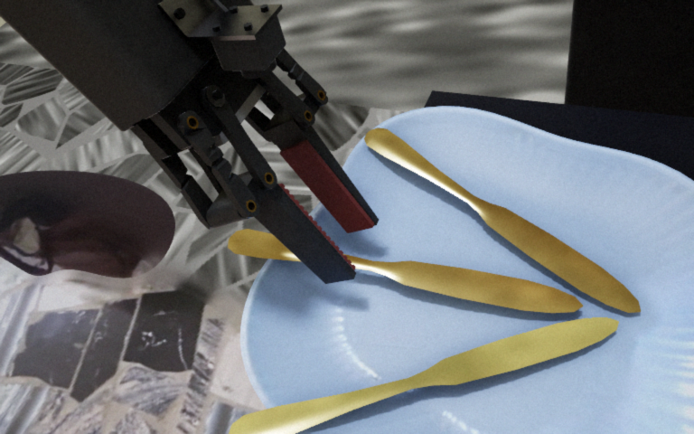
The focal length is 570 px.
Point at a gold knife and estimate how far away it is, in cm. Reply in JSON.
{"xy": [579, 271], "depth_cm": 32.5}
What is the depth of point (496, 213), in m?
0.36
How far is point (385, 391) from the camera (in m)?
0.29
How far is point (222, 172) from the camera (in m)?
0.26
